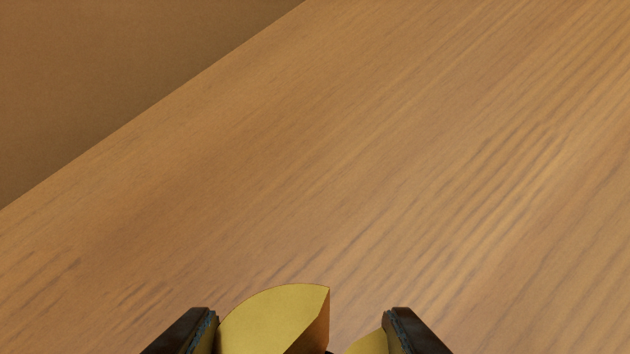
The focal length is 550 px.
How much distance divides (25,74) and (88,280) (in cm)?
9.4

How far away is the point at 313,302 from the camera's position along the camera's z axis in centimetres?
8.3

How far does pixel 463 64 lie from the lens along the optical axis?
0.899 feet

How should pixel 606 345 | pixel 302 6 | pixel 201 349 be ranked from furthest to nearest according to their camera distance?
pixel 302 6, pixel 606 345, pixel 201 349

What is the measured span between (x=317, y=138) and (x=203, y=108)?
66mm

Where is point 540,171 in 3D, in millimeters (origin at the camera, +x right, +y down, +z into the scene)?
(94, -2, 228)

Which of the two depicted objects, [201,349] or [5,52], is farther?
[5,52]

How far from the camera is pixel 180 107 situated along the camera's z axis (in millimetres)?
285

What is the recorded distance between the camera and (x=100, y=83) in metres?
0.265

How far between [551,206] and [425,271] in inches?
2.28

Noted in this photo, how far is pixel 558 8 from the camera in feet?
0.950

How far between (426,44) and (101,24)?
0.160 metres

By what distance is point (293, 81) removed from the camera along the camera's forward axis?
28.5 centimetres

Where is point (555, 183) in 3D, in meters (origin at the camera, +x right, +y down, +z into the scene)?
(0.098, 0.003, 0.224)

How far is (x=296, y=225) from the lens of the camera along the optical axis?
0.753 ft

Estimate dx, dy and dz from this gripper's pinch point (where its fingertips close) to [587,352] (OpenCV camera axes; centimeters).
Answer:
(9.3, 3.3, 9.6)

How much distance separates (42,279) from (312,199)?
119mm

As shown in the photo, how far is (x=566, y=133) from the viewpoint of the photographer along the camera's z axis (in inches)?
9.39

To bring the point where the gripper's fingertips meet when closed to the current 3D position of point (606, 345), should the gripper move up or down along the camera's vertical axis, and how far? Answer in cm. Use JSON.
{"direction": "down", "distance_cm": 3.1}

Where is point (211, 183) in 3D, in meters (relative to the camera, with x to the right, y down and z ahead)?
(-0.047, 0.003, 0.251)

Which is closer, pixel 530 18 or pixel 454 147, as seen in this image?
pixel 454 147

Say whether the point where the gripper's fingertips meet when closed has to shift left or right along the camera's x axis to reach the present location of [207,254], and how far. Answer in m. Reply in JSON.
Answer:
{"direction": "left", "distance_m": 0.042}

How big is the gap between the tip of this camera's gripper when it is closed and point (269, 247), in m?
0.140

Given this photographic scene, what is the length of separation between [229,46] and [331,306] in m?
0.170

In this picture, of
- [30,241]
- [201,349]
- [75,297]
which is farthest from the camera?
[30,241]

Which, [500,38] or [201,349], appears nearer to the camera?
[201,349]

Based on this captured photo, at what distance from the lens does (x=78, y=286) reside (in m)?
0.227
